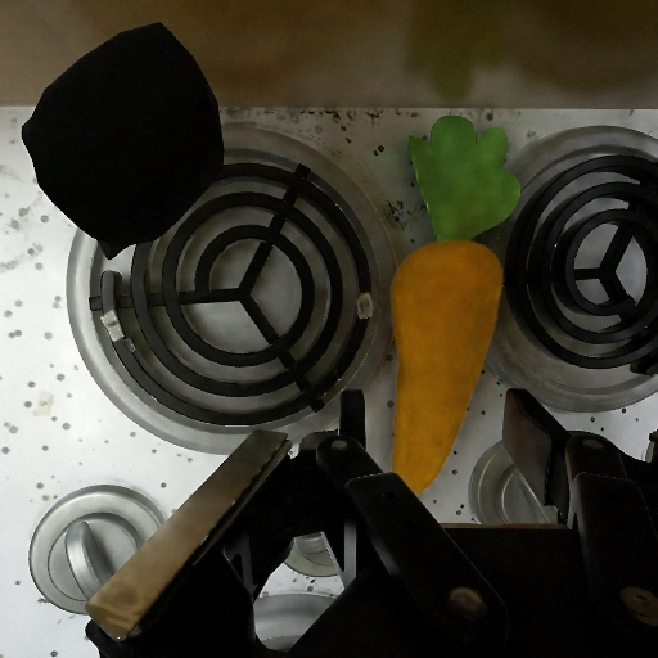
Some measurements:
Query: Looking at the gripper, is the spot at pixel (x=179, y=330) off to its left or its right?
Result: left
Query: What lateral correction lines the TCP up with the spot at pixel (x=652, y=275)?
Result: 4 inches to the right
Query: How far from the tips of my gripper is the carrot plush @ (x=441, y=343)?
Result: 1 inch
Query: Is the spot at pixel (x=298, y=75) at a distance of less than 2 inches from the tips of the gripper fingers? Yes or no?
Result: no
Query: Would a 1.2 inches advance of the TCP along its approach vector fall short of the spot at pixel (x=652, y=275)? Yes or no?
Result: yes
